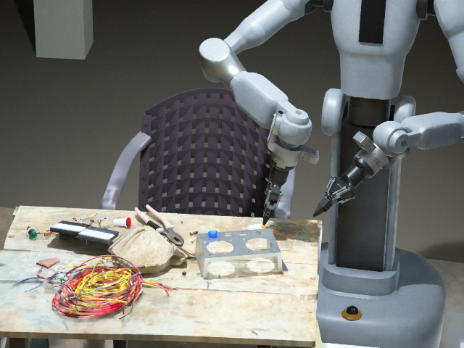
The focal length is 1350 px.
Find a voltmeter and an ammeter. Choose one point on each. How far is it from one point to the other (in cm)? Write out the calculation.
Voltmeter: pixel (100, 235), depth: about 366.5 cm
Ammeter: pixel (69, 235), depth: about 369.4 cm
Offset in the image plane: about 8.6 cm
Depth offset = 369.4 - 366.5 = 2.9 cm
Straight-line distance = sqrt(offset in the image plane^2 + depth offset^2) = sqrt(8.6^2 + 2.9^2) = 9.1 cm
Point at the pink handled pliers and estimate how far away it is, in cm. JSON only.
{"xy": [170, 232], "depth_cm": 377.0}
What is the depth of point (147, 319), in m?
3.398
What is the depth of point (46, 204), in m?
5.470
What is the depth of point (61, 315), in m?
3.405
